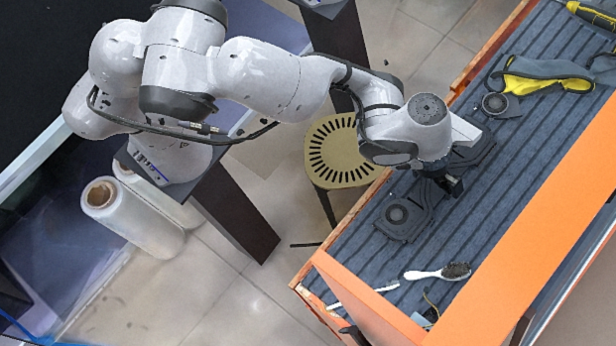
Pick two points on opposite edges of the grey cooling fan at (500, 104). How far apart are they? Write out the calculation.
Physical span ~ 9.0 cm
Edge pixels: (481, 108), (518, 102)
Apparent span = sqrt((518 - 481)**2 + (108 - 102)**2) = 37 px
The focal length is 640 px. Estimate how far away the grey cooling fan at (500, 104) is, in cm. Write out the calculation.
Depth = focal length * physical span / apparent span = 640 * 9.0 / 37 = 155.7 cm
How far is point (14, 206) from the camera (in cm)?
229.7
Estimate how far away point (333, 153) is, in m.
1.923
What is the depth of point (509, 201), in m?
1.425
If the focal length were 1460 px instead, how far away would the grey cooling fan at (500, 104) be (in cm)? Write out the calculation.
Depth = focal length * physical span / apparent span = 1460 * 9.0 / 37 = 355.1 cm
